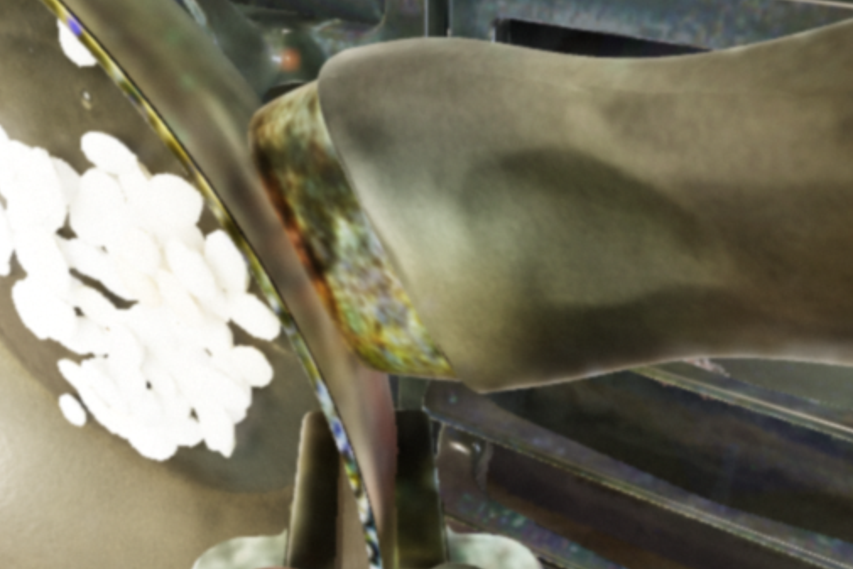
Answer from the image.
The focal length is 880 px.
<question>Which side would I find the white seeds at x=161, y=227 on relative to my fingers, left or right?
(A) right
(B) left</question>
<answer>(B)</answer>
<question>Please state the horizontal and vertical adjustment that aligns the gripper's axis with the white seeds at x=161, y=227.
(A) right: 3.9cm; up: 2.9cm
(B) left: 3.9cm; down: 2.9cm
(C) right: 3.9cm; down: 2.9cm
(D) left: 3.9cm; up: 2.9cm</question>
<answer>(D)</answer>
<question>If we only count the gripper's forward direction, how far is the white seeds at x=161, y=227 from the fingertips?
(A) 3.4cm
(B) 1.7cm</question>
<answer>(A)</answer>
